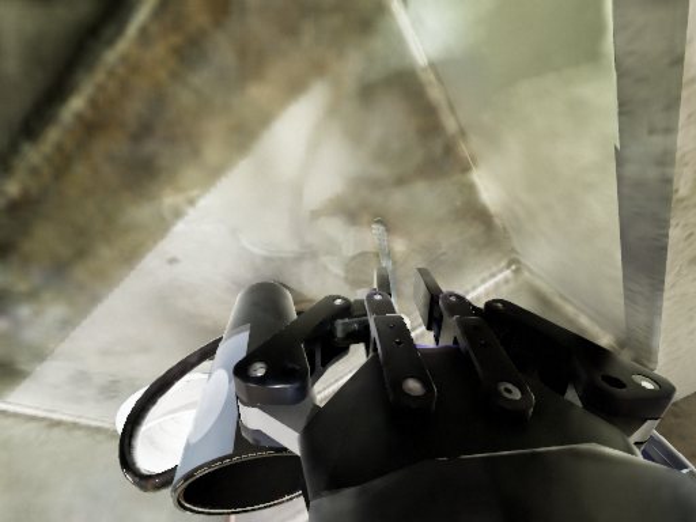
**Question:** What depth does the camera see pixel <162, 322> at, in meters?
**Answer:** 0.277 meters

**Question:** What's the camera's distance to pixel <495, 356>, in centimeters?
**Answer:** 8.3 centimeters

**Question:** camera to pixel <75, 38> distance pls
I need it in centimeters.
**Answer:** 13.3 centimeters

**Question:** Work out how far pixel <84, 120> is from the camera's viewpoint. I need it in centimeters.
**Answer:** 17.1 centimeters

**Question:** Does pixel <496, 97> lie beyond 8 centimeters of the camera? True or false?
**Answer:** true

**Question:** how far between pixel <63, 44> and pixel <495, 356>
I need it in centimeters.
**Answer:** 22.7 centimeters

